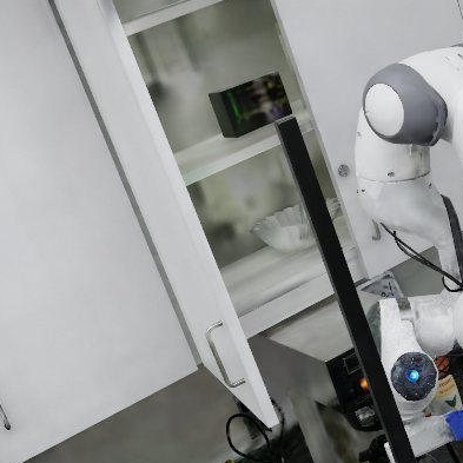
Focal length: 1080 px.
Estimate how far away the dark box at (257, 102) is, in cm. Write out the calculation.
Real span: about 15.2 cm
Endpoints: (217, 117), (286, 92)
Span in the image = sqrt((286 - 217)^2 + (117 - 92)^2) = 73 px
Distance from the camera = focal length * real span / span in the image = 1080 * 15.2 / 73 = 224.9 cm
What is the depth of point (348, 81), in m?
2.11
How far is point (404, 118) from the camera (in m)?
1.38
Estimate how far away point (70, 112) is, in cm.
186.4
